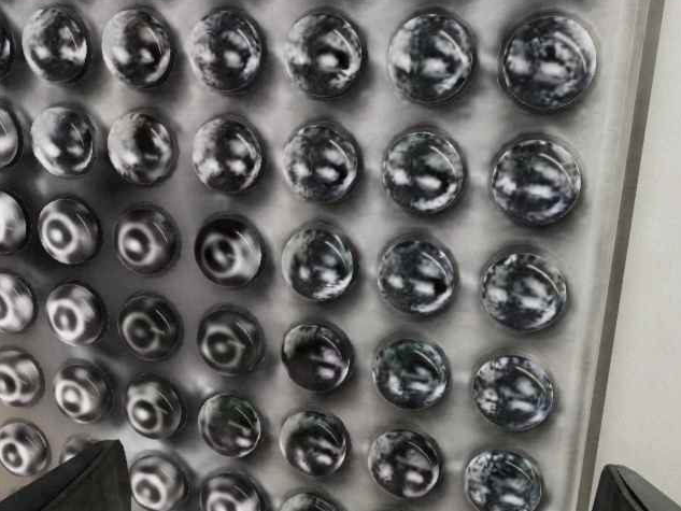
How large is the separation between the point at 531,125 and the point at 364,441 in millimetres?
75

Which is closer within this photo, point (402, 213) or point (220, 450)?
point (402, 213)

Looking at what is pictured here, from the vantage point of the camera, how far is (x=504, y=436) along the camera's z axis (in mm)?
131

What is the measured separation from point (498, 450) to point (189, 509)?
0.260 feet

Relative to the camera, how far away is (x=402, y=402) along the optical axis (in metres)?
0.132

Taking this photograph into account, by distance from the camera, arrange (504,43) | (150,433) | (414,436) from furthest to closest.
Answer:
(150,433) > (414,436) > (504,43)

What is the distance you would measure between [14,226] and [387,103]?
0.309ft

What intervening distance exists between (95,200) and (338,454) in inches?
3.08

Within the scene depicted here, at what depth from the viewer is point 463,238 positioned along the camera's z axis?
0.123m

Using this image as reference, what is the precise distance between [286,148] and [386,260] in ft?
0.096

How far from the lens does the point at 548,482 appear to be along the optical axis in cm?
13.0

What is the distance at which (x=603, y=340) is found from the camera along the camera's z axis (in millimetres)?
126

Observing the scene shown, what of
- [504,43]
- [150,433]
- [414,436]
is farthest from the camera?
[150,433]

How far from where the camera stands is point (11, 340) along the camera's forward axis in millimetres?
169

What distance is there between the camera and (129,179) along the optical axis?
0.464 ft

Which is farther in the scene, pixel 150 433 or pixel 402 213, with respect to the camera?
pixel 150 433

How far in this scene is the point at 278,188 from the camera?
134 mm

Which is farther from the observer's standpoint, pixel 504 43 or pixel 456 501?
pixel 456 501

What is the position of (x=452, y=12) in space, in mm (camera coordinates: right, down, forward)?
(20, -43, 114)

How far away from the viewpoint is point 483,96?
116 mm

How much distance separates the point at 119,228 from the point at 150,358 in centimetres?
3.1

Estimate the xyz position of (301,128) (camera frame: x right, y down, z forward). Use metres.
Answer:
(-0.008, -0.025, 0.130)

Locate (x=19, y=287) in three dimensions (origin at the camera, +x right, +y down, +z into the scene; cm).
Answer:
(-7.8, 0.8, 16.1)
